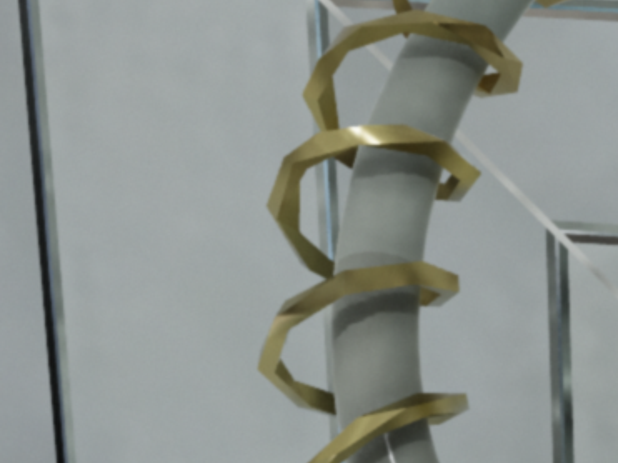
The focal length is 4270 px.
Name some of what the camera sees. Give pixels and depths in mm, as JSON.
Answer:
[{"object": "brass tap spout", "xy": [317, 100], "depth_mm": 591}]

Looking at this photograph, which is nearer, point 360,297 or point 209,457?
point 360,297

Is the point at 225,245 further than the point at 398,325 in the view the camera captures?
Yes

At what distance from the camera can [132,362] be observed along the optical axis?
0.860 m

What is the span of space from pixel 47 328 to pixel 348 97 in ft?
0.278

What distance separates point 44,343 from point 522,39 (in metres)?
0.124

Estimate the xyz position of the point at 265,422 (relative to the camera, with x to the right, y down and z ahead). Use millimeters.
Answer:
(-9, 38, 857)

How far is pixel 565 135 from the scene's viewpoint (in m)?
0.815

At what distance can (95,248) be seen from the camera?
0.853 meters

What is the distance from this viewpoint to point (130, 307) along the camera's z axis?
0.856m

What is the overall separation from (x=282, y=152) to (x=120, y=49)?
0.038 meters

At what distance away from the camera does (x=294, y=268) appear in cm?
84.2

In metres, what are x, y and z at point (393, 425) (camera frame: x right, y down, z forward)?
(0.011, 0.025, 0.555)

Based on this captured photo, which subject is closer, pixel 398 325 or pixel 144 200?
pixel 398 325

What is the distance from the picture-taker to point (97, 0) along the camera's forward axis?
0.833 m

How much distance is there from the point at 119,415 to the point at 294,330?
0.044 m

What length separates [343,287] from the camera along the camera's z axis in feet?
1.837

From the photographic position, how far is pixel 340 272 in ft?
1.837
